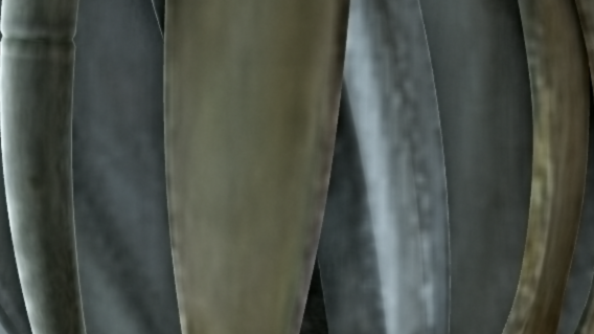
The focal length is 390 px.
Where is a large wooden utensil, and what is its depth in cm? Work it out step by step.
Location: (244, 120)
Edge pixels: (164, 132), (334, 143)
Size in pixels = √((334 − 164)² + (143 − 132)²) = 170 px
True size ≈ 2.2 cm
Distance = focal length × true size / size in pixels = 390 × 2.2 / 170 = 5.0 cm
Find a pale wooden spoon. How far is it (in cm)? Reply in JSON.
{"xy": [27, 157], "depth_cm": 4.6}
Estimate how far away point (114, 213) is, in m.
0.108
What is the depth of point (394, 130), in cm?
6.8
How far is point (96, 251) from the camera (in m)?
0.105
